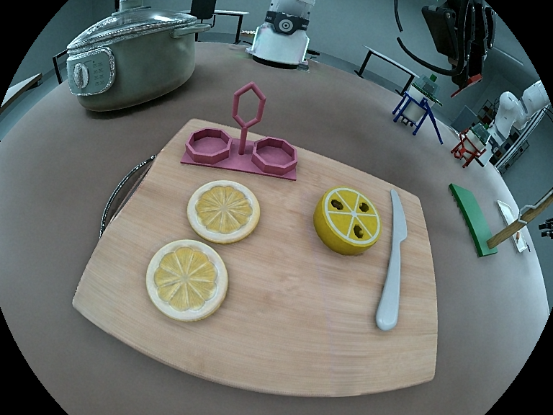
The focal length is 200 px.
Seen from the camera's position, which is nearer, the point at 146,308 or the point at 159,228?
the point at 146,308

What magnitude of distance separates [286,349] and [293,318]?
2.3cm

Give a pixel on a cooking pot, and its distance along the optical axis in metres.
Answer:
[148,18], 0.149 metres

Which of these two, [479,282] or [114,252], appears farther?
[479,282]

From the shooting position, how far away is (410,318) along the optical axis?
0.142 m

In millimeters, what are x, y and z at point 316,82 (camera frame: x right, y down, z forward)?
(104, -324, 449)

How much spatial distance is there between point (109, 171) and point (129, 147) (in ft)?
0.141

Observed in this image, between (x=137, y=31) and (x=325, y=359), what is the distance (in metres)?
0.400

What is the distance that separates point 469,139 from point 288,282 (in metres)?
0.719

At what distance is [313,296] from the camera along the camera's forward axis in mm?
140

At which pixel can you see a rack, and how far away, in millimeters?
(217, 142), 203 millimeters

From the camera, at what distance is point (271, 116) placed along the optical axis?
0.970 feet

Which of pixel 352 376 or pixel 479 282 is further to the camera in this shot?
pixel 479 282

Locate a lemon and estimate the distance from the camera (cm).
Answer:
(335,231), 15.2 cm

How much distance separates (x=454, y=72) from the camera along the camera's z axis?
0.107m

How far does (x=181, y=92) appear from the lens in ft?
0.963

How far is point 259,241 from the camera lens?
156 mm

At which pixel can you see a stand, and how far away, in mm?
(471, 207), 306 mm

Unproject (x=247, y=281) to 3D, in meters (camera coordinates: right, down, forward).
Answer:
(-0.021, 0.052, 0.136)

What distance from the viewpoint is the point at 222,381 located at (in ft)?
0.304

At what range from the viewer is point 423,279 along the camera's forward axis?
0.552ft
